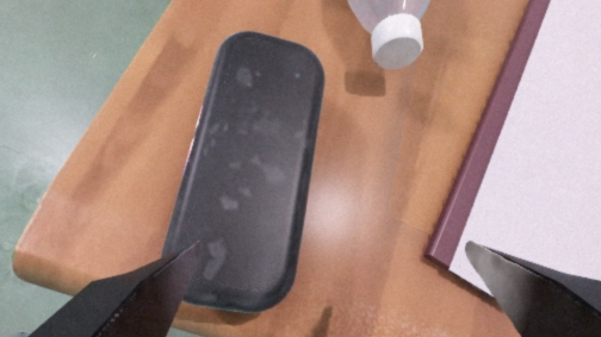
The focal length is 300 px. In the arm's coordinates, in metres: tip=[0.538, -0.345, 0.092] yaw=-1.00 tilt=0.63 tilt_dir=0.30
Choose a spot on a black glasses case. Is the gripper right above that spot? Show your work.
Black glasses case: at (273, 107)
Going straight down, the gripper lands at: (297, 257)
Offset right in the picture: about -0.020 m
Offset up in the picture: about 0.073 m
Picture right, in the arm's axes = (cos(yaw), sin(yaw)) = (cos(-1.00), sin(-1.00)) = (0.540, -0.841)
Picture up, in the arm's axes = (-sin(yaw), cos(yaw)) = (0.841, 0.540)
Move = offset right * picture right + offset up * picture up = -0.020 * (0.540, -0.841) + 0.073 * (0.841, 0.540) = (0.051, 0.056) m
Goal = tip + move = (0.538, -0.345) + (0.051, 0.056) = (0.589, -0.289) m
Distance to move = sqrt(0.051^2 + 0.056^2) = 0.076 m
Lined up (within 0.02 m)? 0.076 >= 0.02, so no
